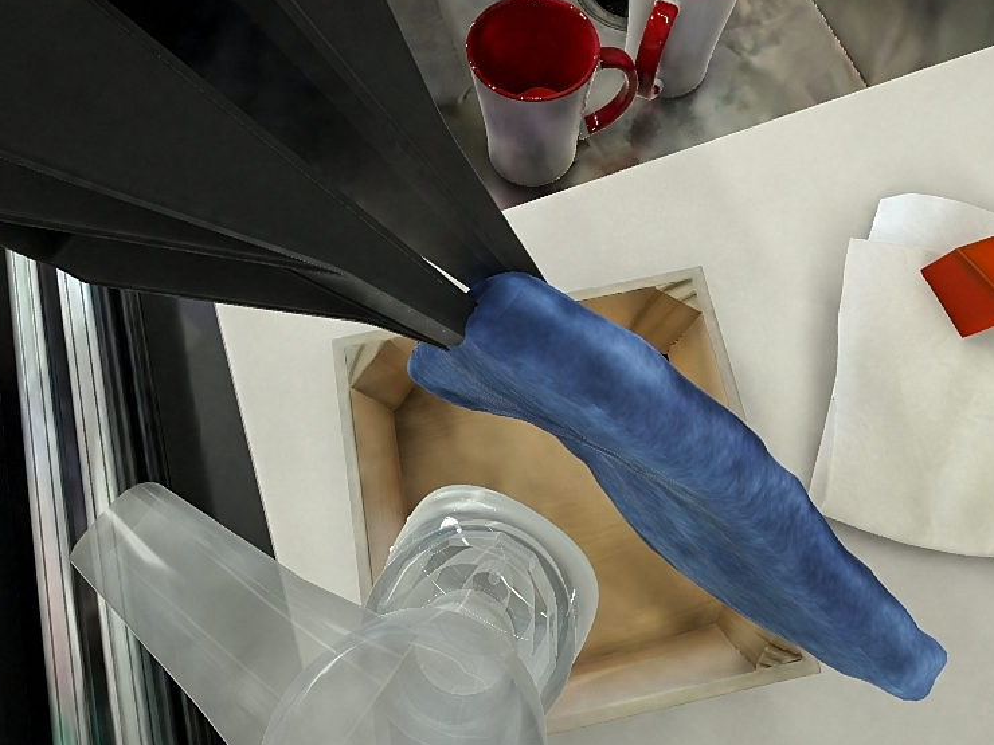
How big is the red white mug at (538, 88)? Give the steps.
True size: about 12.5 cm
Endpoints: (472, 24), (587, 136)
Apparent size = sqrt((587 - 472)^2 + (136 - 24)^2) = 161 px
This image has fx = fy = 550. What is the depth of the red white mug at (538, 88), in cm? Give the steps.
Distance from the camera = focal length * true size / apparent size = 550 * 12.5 / 161 = 42.7 cm
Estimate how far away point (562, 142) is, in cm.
41.3
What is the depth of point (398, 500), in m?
0.22
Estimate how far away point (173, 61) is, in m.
0.05
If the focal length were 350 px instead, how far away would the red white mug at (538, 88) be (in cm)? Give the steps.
Distance from the camera = focal length * true size / apparent size = 350 * 12.5 / 161 = 27.2 cm
